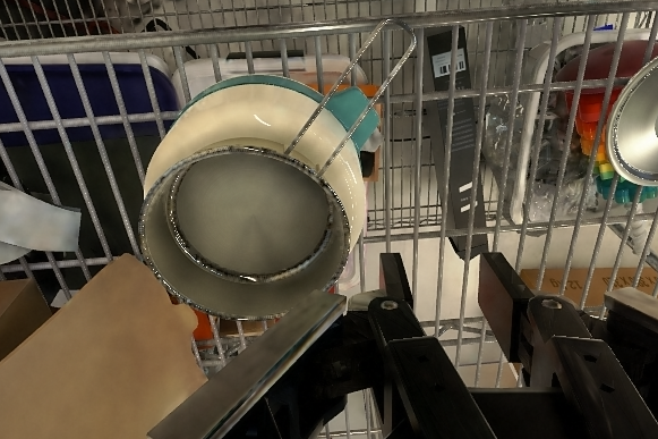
pixel (x=355, y=141) vertical offset from gripper line, end-effector frame (cm; use signs: + is down) = -3.5
the small silver saucepan located at (x=275, y=217) lateral position vs fingertips (cm; count left as positive) = +7.4
pixel (x=355, y=141) lateral side relative to the gripper = left
sideways alignment to pixel (x=343, y=231) (cm; positive means left) = +3.7
the small silver saucepan located at (x=275, y=217) ahead of fingertips along the gripper's axis (cm) = 6.9
